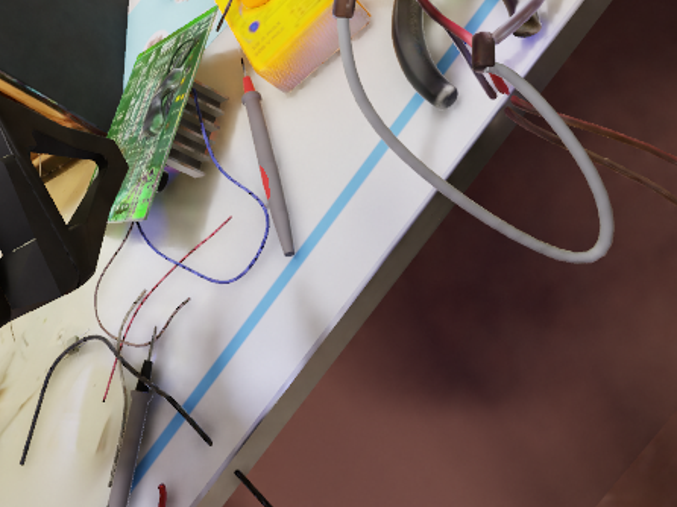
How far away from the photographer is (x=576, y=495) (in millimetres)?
1042

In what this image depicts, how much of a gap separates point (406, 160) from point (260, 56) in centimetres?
13.6

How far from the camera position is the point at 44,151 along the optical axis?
21.3 cm

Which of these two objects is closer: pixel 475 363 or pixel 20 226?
pixel 20 226

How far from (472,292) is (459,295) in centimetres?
2.3

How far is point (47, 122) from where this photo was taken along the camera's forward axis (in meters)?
0.207

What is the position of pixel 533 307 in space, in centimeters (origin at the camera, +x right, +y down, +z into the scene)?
(27.6, 6.8, 113.9)

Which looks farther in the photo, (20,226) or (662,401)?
(662,401)

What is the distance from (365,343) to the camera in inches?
49.85

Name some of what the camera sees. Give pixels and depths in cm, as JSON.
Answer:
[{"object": "grey multimeter probe", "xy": [267, 169], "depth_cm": 38.6}]

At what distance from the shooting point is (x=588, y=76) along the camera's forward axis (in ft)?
3.948

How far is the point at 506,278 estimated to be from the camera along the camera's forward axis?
3.848 ft

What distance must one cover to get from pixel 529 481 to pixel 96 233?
97.3 cm

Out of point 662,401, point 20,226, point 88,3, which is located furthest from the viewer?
point 662,401

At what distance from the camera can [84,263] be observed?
0.189m

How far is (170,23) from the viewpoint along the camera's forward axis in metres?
0.516

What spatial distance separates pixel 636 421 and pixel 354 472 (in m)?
0.423

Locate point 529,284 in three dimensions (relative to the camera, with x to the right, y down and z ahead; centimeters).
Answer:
(27.5, 3.4, 115.2)
